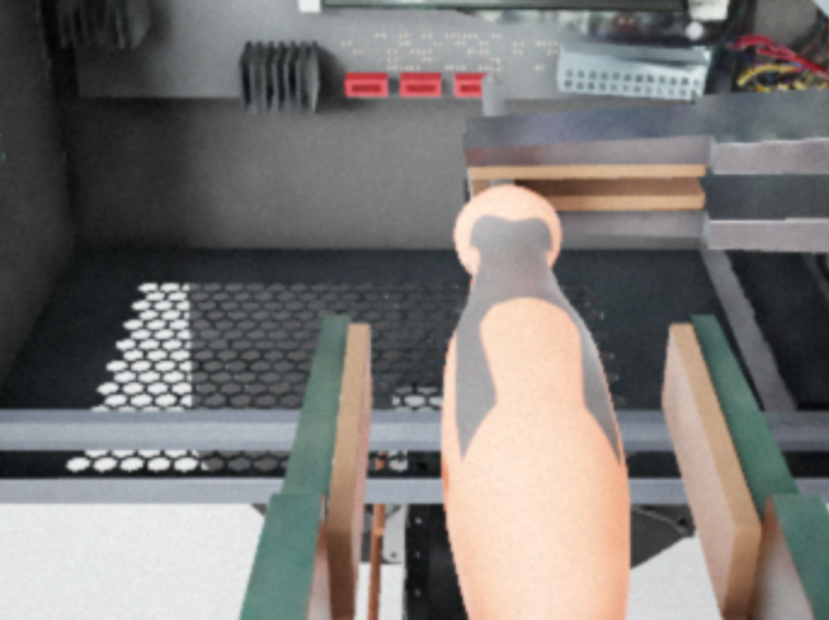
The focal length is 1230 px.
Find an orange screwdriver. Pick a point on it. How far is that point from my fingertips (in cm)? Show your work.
Where the fingertips would meet: pixel (518, 363), depth ~ 18.8 cm
Orange screwdriver: pixel (517, 420), depth ~ 15.4 cm
Ahead = object depth - fingertip depth = 15.4 - 18.8 = -3.4 cm
Right of the fingertips ~ -0.2 cm
Down from the fingertips ~ 0.5 cm
Total distance = sqrt(ahead**2 + right**2 + down**2) = sqrt((-3.4)**2 + (-0.2)**2 + 0.5**2) = 3.4 cm
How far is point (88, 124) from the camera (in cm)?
48.0
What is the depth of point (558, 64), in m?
0.453
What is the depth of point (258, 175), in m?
0.491
